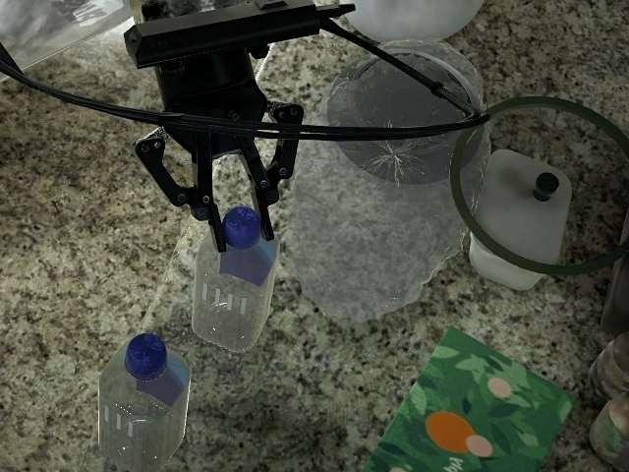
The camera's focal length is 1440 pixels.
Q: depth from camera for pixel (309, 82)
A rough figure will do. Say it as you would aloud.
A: one hundred forty-four centimetres
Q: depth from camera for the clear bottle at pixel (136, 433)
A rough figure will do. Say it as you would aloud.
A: one hundred thirteen centimetres
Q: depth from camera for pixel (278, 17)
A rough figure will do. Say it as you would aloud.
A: one hundred three centimetres
